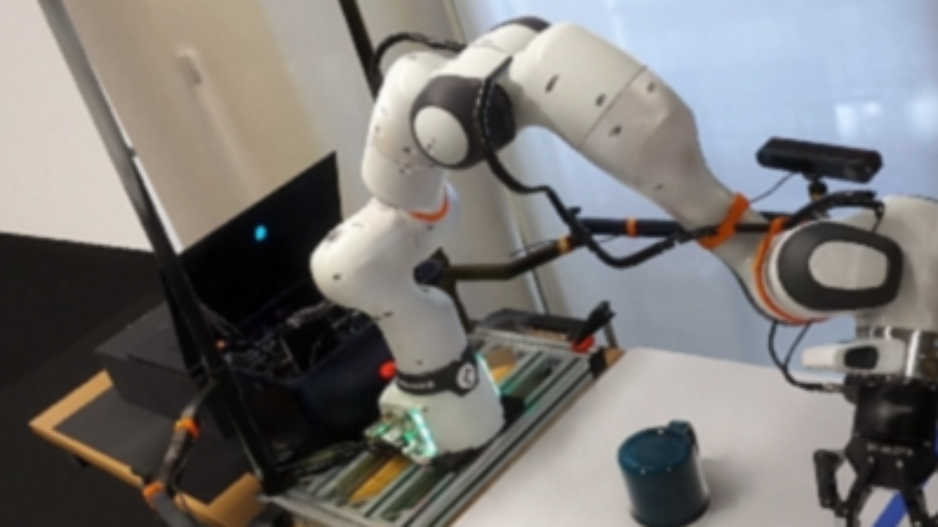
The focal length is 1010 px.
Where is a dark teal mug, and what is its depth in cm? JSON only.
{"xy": [650, 483], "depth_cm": 124.1}
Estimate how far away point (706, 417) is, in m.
1.435
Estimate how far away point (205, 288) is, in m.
1.733
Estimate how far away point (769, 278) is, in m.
1.011
